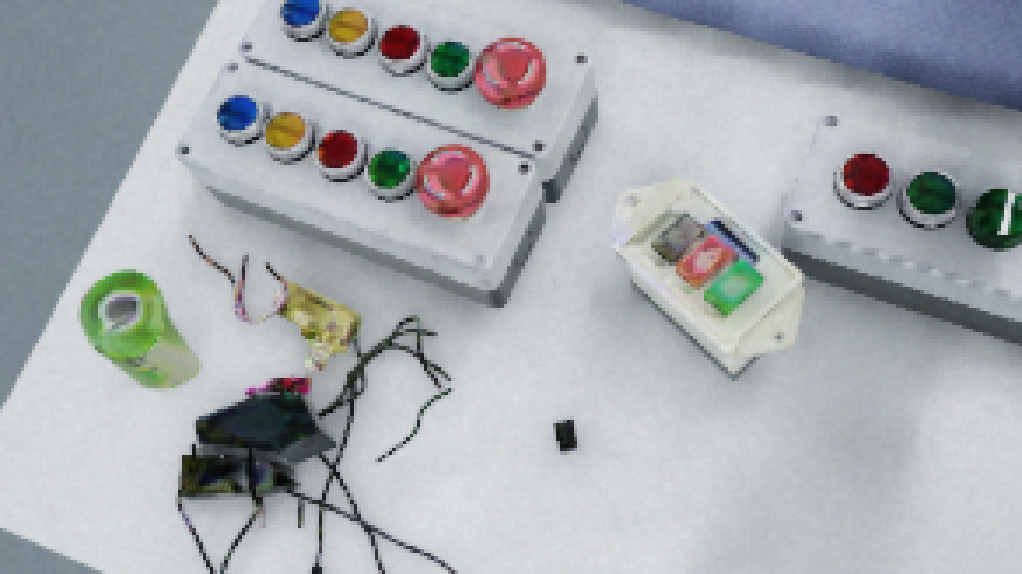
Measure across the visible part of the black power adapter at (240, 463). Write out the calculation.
True size ≈ 5.8 cm
Opposite edges: (196, 427), (276, 493)
Size in pixels = √((276 − 196)² + (493 − 427)²) = 104 px
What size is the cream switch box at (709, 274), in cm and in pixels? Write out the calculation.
True size ≈ 12.0 cm
Opposite edges: (621, 192), (789, 349)
Size in pixels = √((789 − 621)² + (349 − 192)²) = 230 px
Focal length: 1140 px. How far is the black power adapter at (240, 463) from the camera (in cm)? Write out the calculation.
Distance = focal length × true size / size in pixels = 1140 × 5.8 / 104 = 63.6 cm
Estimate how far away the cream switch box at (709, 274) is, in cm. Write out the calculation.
Distance = focal length × true size / size in pixels = 1140 × 12.0 / 230 = 59.5 cm
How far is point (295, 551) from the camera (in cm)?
62.9
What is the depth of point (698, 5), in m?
0.677
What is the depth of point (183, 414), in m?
0.668
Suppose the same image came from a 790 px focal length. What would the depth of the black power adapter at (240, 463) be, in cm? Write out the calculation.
Distance = focal length × true size / size in pixels = 790 × 5.8 / 104 = 44.1 cm
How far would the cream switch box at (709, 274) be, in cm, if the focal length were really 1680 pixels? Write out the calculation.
Distance = focal length × true size / size in pixels = 1680 × 12.0 / 230 = 87.7 cm
